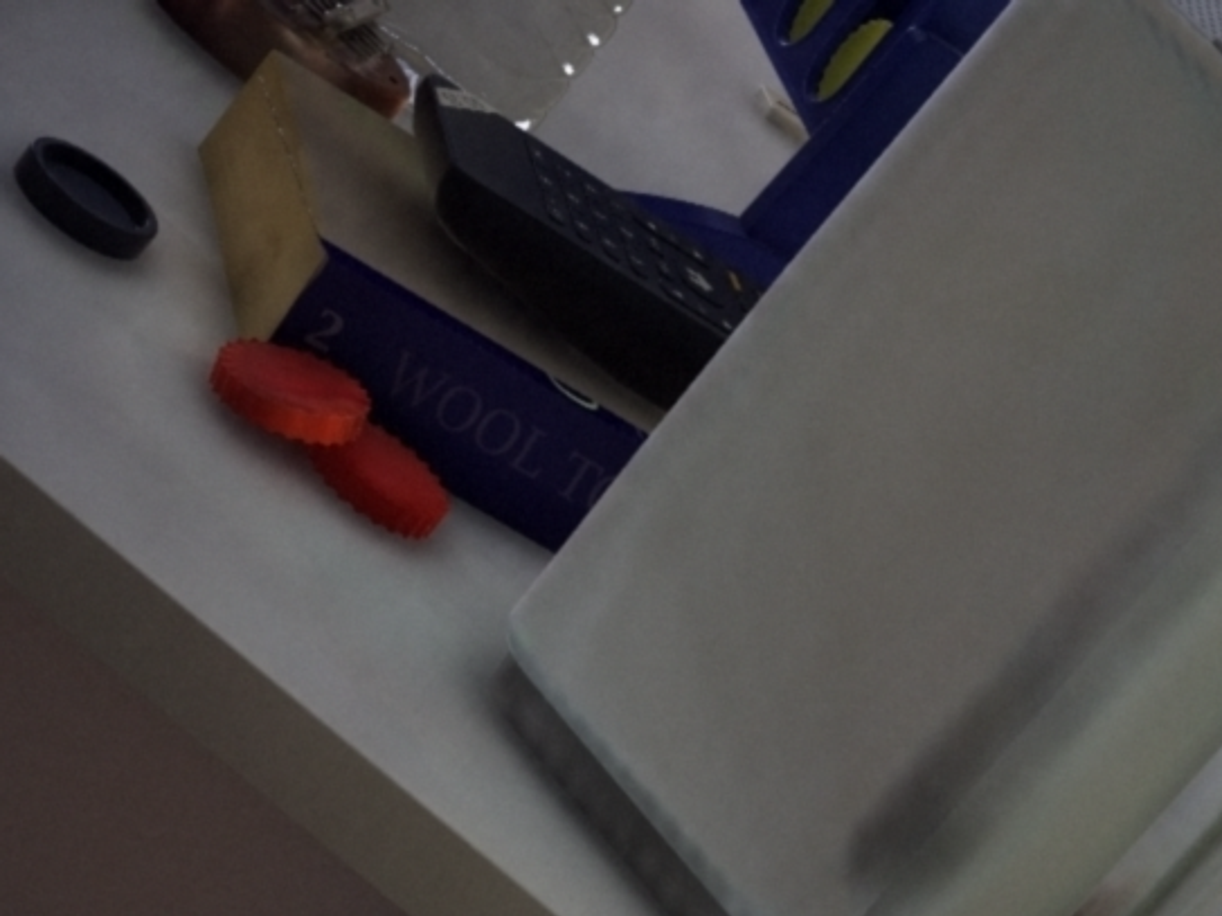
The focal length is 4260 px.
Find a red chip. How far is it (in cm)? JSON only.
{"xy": [264, 392], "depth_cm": 85.0}
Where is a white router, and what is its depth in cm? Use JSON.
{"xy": [935, 518], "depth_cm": 78.0}
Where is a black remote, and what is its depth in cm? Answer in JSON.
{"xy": [588, 235], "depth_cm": 91.6}
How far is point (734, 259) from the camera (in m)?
1.133
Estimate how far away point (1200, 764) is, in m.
0.844
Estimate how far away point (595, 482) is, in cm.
91.1
